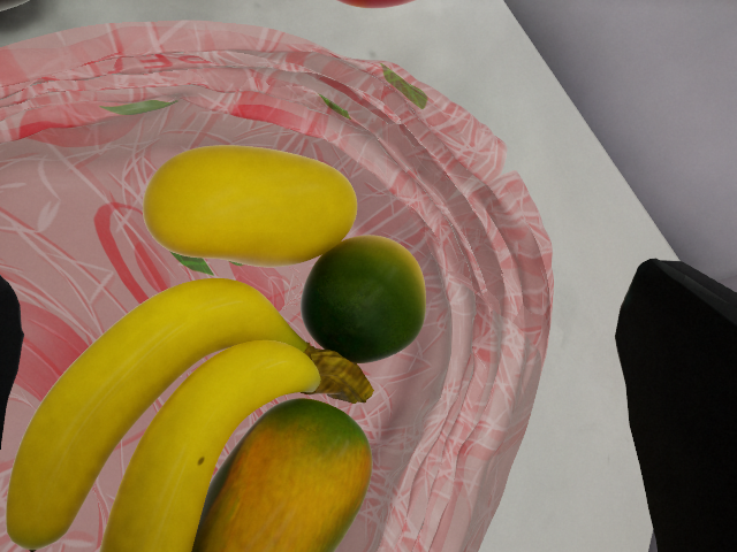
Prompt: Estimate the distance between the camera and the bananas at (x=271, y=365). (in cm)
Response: 26.9

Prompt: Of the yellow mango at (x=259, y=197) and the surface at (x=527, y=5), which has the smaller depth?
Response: yellow mango at (x=259, y=197)

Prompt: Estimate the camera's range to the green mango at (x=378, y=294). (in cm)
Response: 31.1

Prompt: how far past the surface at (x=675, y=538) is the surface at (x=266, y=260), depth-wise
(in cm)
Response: 24.4

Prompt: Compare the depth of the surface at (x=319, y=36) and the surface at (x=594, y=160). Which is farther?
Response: surface at (x=594, y=160)

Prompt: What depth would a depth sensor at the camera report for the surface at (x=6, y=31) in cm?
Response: 30.3

